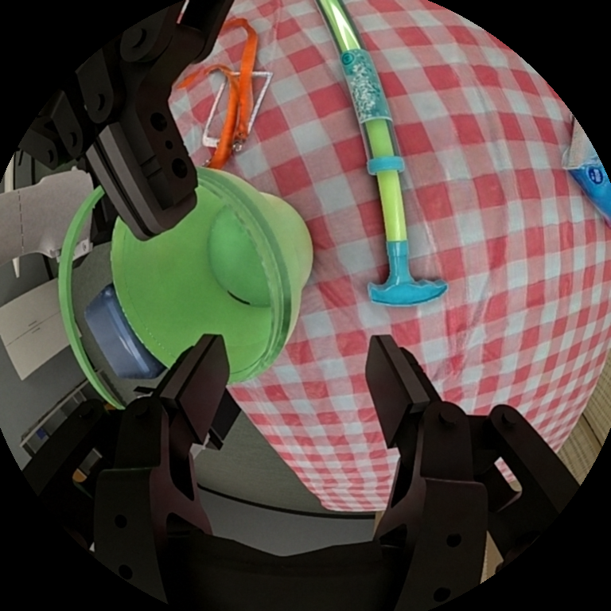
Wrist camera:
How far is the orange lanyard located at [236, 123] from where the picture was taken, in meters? 0.170 meters.
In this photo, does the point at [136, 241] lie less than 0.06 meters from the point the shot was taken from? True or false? False.
